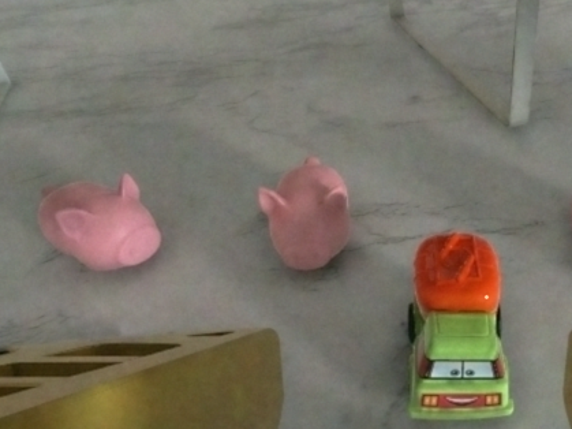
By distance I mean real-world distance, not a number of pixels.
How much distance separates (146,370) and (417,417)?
0.113m

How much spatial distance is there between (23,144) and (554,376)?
1.004 ft

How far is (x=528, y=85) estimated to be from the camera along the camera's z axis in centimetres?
25.0

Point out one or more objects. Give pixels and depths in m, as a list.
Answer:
- pink toy [130, 228]: 0.224 m

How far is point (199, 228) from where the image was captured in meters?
0.246

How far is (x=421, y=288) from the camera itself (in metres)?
0.144

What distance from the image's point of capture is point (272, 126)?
0.312 meters

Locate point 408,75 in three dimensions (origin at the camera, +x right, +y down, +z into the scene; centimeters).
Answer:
(8.4, -9.0, 34.0)

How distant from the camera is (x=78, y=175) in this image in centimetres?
30.2

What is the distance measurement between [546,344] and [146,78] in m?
0.324

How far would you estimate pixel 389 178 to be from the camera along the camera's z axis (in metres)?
0.250

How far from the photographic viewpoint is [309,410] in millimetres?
160

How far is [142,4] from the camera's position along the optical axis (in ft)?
1.796

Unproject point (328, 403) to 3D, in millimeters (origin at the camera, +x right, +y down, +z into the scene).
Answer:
(15, 58, 160)

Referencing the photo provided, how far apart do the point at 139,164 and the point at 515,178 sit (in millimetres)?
191
